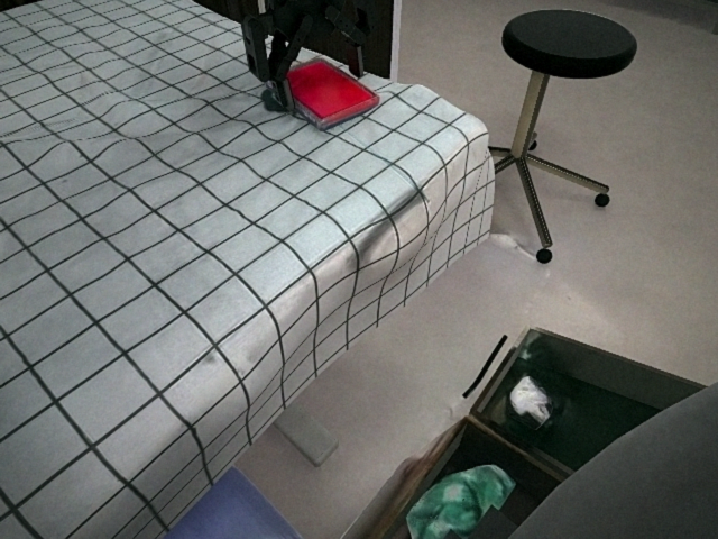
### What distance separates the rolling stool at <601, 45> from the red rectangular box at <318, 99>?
101.9 centimeters.

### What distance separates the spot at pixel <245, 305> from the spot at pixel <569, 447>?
75.0 centimeters.

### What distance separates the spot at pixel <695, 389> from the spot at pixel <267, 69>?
87.1 centimeters.

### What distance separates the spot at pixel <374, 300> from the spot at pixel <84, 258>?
26.6 centimeters.

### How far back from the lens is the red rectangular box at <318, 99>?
53.8 centimeters.

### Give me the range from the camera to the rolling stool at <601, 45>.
122.2 centimeters.

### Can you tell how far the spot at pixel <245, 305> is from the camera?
36.3 centimeters.

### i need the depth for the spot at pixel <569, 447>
87.5 centimeters.

